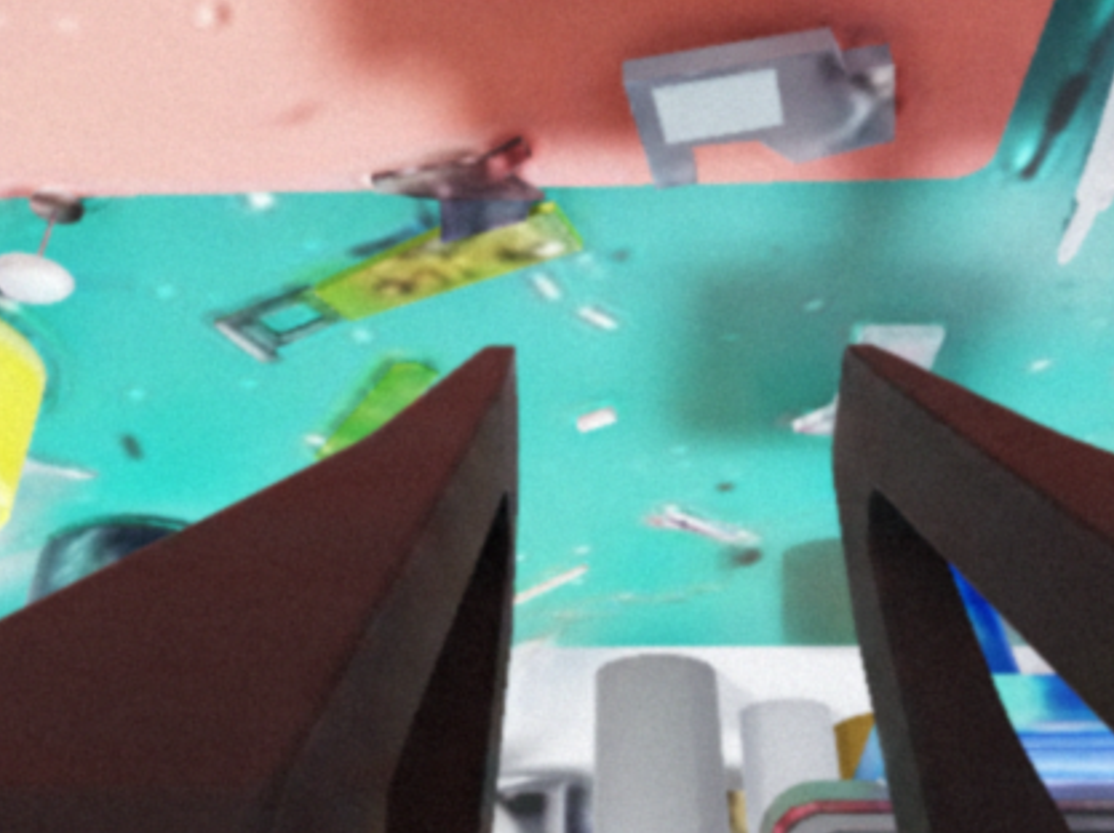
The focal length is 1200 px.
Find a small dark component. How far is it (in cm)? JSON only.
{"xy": [484, 174], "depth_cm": 15.5}
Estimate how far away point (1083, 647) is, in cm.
6.3
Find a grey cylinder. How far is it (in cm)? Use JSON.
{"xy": [674, 826], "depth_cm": 27.7}
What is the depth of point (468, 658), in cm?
9.5
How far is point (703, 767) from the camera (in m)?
0.288
